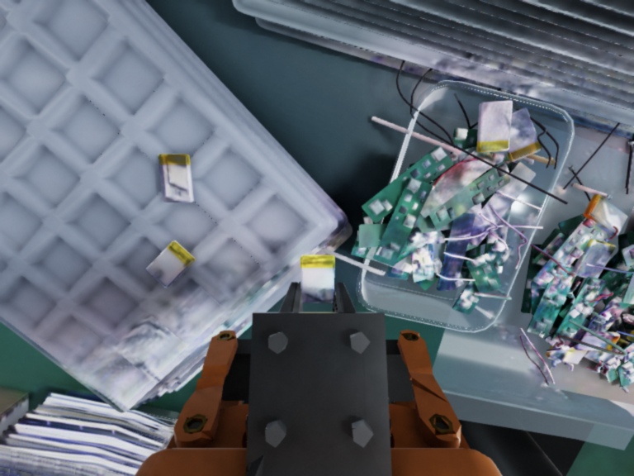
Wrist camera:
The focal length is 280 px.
Q1. What's the camera depth reading for the long board at 410,202 (cm)? Leave out the unit.
A1. 20.0

Q2. From the camera, how far is the boards at 484,213 (cm)? Leave out the unit.
A2. 21.7

Q3. Tell me how far into the scene point 15,397 sits, measured from the camera. (Unit: cm) Leave out the unit.
A3. 106.8

Q4. Estimate the depth separation of point 165,399 relative to point 420,268. (Unit: cm) Leave out the unit.
A4. 88.2

Q5. What is the depth value of the silver battery at 181,181 (cm)? Leave out the unit.
A5. 19.6

Q6. What's the z-distance of point 118,341 from the camera (cm)? Leave out the unit.
A6. 23.0

